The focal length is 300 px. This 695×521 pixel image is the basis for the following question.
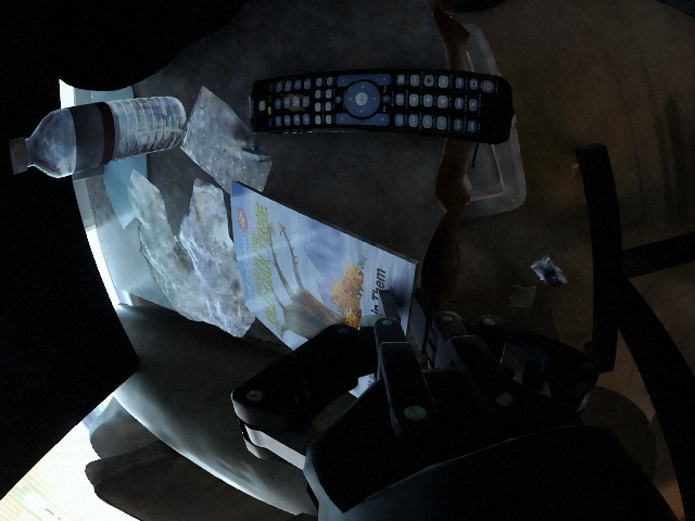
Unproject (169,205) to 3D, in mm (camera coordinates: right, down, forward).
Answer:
(-232, -72, 347)

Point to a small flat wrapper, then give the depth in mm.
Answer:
[220,159], 278 mm

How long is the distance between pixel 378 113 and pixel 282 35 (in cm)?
12.7

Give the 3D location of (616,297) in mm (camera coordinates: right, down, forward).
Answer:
(548, 76, 447)

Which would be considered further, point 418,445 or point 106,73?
point 106,73

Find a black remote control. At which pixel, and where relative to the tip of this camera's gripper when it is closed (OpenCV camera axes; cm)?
[428,102], offset (2.2, -12.8, 0.2)

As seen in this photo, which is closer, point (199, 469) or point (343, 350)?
point (343, 350)

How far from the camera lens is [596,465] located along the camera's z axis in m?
0.027

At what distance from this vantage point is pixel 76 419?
0.241 m

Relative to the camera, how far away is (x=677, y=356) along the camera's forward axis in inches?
9.64

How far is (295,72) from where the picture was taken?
22.2cm

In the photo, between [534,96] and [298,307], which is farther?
[534,96]

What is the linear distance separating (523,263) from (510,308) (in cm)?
13.3

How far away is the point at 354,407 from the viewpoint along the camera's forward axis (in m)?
0.081

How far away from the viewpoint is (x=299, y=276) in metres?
0.232

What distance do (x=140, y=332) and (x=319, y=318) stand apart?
354mm

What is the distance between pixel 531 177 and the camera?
2.126 ft

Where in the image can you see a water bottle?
(93, 141)

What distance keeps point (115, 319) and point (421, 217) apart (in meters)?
0.410

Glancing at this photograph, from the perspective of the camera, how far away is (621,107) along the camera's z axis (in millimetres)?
469

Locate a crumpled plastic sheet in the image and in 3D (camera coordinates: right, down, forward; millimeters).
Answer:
(215, 293), at (-161, 41, 347)
